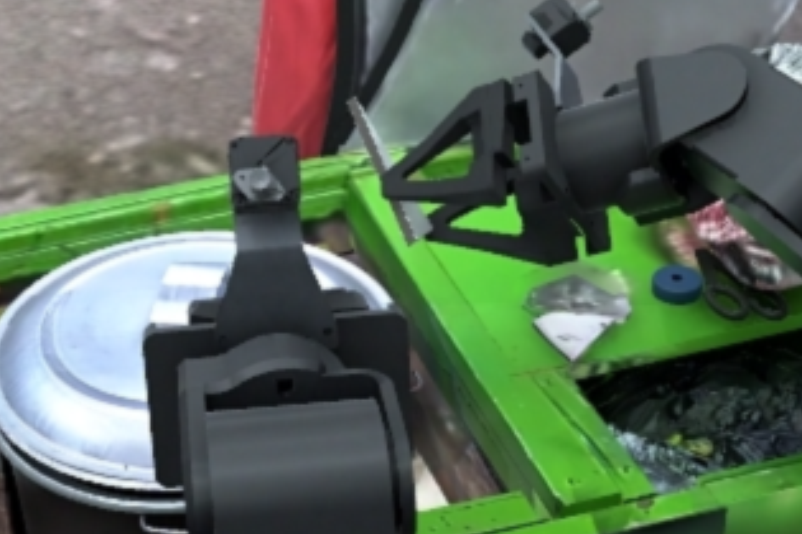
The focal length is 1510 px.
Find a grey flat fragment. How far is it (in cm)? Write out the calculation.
Position in the image: (576, 291)
Edges: (527, 292), (628, 301)
Span in pixels = sqrt((628 - 527)**2 + (301 - 292)**2) = 101 px
Actual span ~ 6.4 cm
Distance from the camera = focal length * actual span / span in pixels = 1510 * 6.4 / 101 = 95.7 cm
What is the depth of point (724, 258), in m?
0.960
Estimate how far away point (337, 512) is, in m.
0.478
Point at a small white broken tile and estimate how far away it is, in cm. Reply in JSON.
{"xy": [586, 331], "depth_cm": 94.3}
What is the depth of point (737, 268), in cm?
95.0
